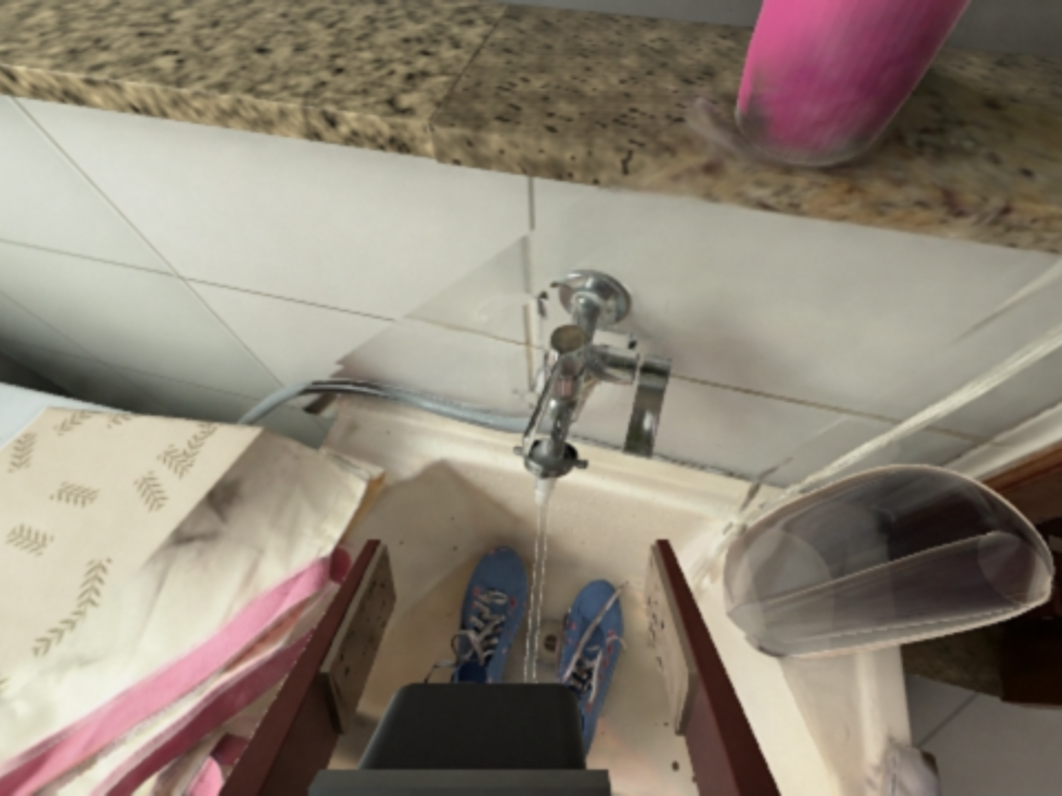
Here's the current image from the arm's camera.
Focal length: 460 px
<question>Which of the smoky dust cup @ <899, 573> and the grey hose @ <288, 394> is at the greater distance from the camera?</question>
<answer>grey hose</answer>
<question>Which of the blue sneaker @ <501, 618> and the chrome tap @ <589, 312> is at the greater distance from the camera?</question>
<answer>blue sneaker</answer>
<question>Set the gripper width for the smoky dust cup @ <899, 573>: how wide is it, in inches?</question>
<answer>4.0</answer>
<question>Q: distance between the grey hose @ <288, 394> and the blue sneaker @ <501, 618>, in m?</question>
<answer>0.378</answer>
